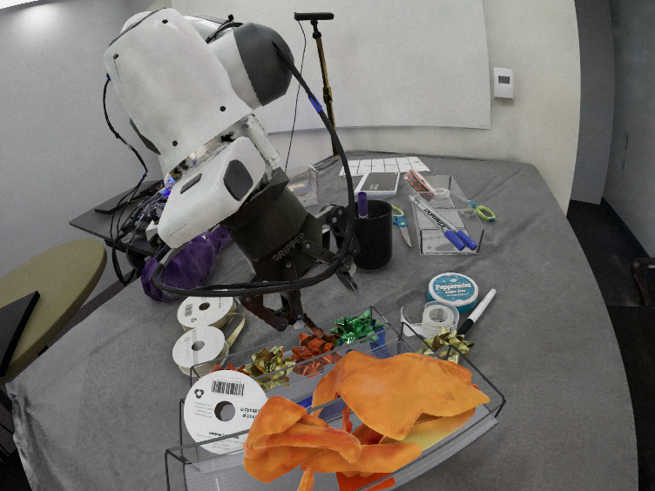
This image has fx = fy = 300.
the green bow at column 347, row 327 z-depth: 14.0 inches
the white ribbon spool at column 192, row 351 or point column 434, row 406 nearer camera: point column 434, row 406
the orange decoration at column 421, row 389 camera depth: 6.5 inches
